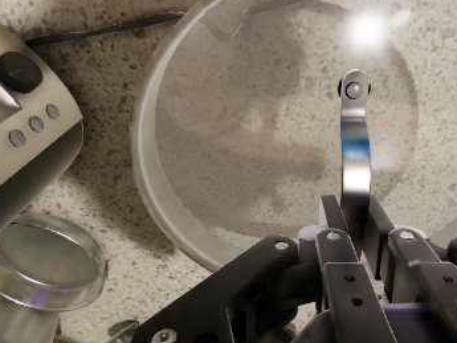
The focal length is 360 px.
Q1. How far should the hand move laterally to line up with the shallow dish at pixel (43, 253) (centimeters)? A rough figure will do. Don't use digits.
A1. twenty-nine centimetres left

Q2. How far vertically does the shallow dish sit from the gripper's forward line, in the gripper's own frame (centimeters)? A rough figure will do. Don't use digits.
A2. fourteen centimetres down

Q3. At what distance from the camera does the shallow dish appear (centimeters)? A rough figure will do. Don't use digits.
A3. thirty-nine centimetres

